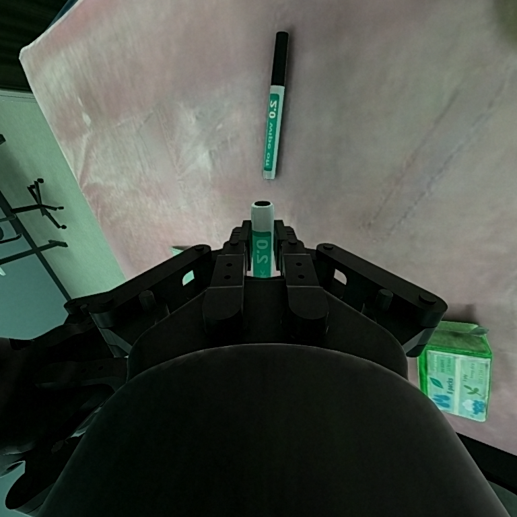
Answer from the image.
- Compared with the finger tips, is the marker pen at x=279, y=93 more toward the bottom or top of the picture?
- The marker pen at x=279, y=93 is nearer the top of the picture than the finger tips.
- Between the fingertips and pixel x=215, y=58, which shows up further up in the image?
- Pixel x=215, y=58 is further up in the image.
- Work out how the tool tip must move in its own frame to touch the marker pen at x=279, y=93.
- Roughly 18 millimetres to the right, 106 millimetres up and 163 millimetres forward.
